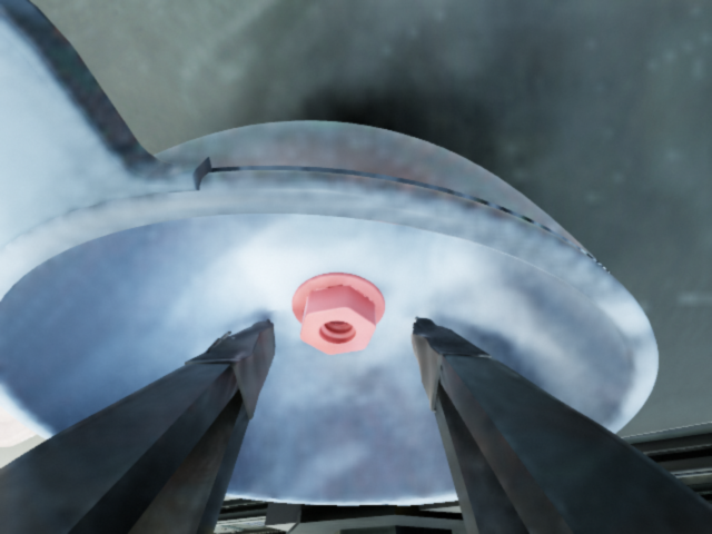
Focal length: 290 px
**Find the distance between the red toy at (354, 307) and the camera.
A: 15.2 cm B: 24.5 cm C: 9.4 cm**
C: 9.4 cm

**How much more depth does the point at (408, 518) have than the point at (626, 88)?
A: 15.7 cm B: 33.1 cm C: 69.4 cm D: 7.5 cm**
A: 15.7 cm

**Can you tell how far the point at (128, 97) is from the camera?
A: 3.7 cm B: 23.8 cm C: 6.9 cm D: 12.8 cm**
C: 6.9 cm

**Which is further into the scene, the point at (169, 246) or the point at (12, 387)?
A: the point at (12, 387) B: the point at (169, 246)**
B: the point at (169, 246)

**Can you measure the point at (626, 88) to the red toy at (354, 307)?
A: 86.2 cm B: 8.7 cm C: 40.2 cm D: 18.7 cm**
B: 8.7 cm

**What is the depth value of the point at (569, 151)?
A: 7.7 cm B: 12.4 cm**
A: 7.7 cm

